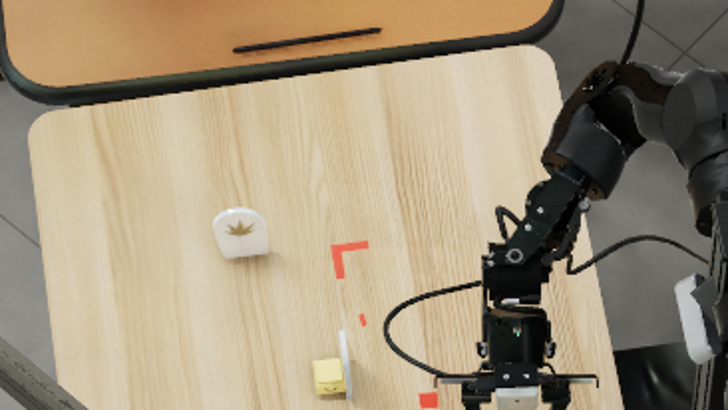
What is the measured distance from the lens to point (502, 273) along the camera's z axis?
3877mm

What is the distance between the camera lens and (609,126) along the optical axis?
13.012 ft

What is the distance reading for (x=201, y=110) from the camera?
4337mm

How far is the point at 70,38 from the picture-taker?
4373 mm

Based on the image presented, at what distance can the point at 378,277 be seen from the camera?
4230 mm

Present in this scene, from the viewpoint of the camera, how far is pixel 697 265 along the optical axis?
507.8cm

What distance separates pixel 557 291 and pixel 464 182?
17.2cm

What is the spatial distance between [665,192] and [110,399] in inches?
47.44

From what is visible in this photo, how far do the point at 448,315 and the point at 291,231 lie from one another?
0.203 meters

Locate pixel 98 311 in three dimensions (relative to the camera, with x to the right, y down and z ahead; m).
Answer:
(-0.292, 0.117, 4.215)

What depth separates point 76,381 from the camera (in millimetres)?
4175

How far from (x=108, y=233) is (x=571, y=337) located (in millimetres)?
529

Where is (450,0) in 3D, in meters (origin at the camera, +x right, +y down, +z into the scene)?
(0.099, -0.234, 4.391)

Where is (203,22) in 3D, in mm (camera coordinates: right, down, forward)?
(-183, -208, 4381)

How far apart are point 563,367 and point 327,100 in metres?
0.427

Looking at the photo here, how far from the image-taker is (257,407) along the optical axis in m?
4.156

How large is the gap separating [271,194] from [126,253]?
17.6 centimetres

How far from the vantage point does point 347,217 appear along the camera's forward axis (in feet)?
13.999
